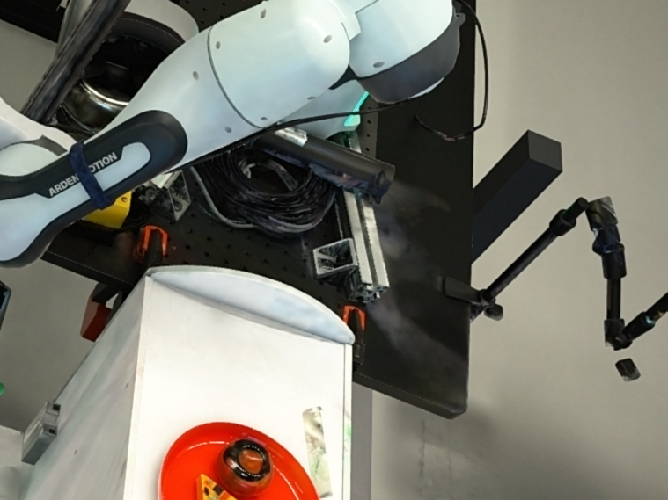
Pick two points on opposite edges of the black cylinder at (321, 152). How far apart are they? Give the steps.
Real size ≈ 4.7 cm
Edge pixels: (312, 175), (327, 140)
Apparent size = sqrt((327 - 312)^2 + (175 - 140)^2) = 38 px
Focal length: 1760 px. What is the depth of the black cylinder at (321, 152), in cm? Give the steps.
Distance from the camera = focal length * real size / apparent size = 1760 * 4.7 / 38 = 217.7 cm
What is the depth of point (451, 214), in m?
2.34
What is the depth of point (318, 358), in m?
1.95
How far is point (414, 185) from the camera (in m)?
2.34
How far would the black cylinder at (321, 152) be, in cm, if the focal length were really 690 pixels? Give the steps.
Distance from the camera = focal length * real size / apparent size = 690 * 4.7 / 38 = 85.3 cm
